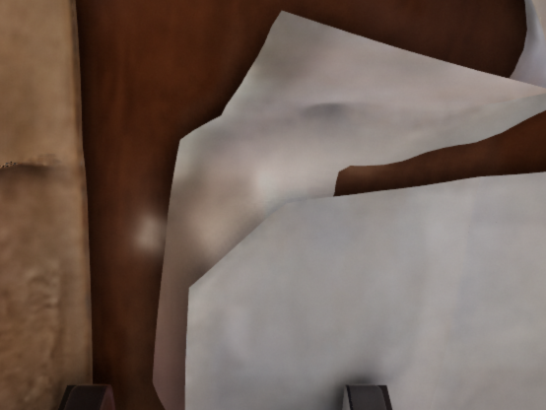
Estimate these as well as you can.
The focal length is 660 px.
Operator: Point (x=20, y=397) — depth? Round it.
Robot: 12 centimetres
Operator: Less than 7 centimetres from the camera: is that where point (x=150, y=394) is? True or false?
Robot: False
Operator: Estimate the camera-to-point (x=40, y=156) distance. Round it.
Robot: 9 centimetres
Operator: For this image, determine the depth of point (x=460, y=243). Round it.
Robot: 11 centimetres
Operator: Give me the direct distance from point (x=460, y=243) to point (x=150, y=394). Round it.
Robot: 7 centimetres
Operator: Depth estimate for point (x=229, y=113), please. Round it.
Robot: 10 centimetres
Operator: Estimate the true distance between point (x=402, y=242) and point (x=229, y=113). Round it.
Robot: 4 centimetres
